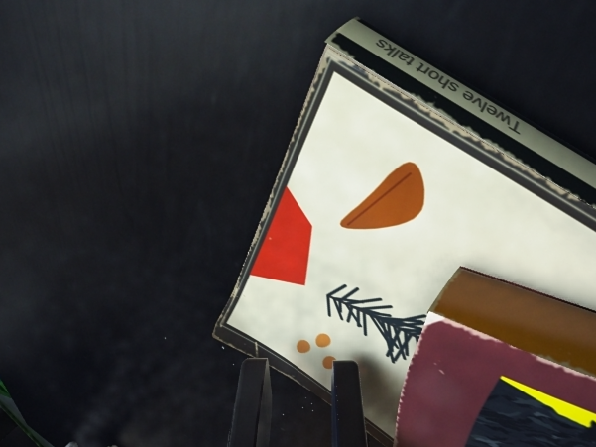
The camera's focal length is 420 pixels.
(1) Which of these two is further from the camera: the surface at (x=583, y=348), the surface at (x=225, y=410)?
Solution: surface at (x=225, y=410)
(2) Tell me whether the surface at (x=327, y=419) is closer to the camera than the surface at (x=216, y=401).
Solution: yep
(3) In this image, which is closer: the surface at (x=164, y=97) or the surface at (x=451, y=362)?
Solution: surface at (x=451, y=362)
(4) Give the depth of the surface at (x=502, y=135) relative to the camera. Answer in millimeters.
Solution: 73
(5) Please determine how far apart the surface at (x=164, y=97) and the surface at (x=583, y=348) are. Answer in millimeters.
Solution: 121
